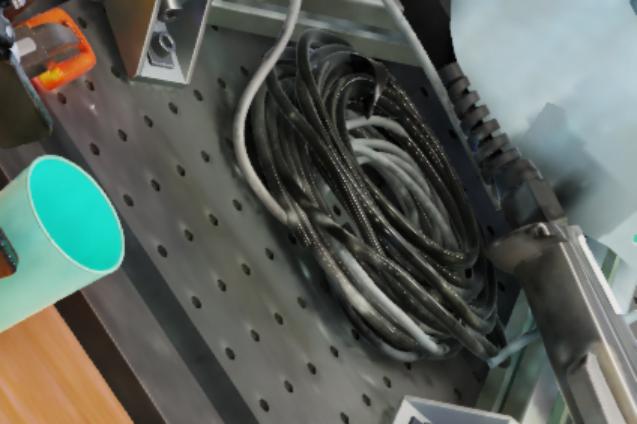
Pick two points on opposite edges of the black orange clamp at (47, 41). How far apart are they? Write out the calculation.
Physical span ≈ 3.0 cm
Edges: (35, 16), (68, 82)
Span in the image = sqrt((68 - 35)^2 + (82 - 16)^2) = 74 px
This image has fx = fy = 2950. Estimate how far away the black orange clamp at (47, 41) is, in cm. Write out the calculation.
Distance = focal length * physical span / span in the image = 2950 * 3.0 / 74 = 119.6 cm
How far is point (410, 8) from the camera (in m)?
1.414
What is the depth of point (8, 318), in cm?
107.4
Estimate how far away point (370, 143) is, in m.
1.367
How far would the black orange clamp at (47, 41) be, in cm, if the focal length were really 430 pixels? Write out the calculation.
Distance = focal length * physical span / span in the image = 430 * 3.0 / 74 = 17.4 cm
